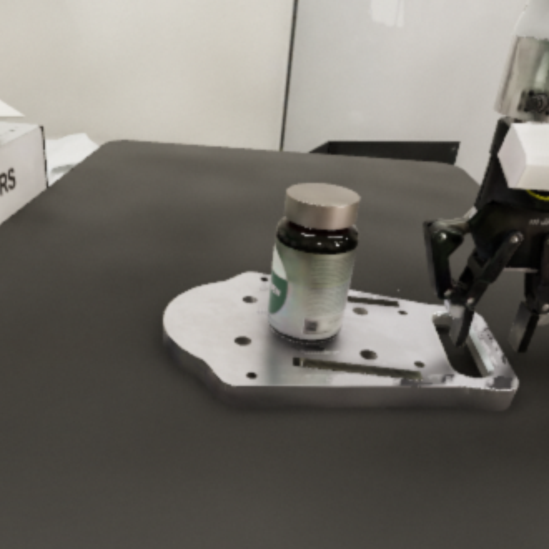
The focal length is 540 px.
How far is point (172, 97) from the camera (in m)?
1.73
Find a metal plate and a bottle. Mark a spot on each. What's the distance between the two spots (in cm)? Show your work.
Metal plate: at (411, 353), depth ≈ 43.1 cm
Bottle: at (308, 262), depth ≈ 39.8 cm
Offset in the image plane ≈ 11.3 cm
Depth offset = 43.1 - 39.8 = 3.3 cm
Straight-line distance = sqrt(offset in the image plane^2 + depth offset^2) = sqrt(11.3^2 + 3.3^2) = 11.8 cm
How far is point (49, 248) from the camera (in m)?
0.62
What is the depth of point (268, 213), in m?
0.76
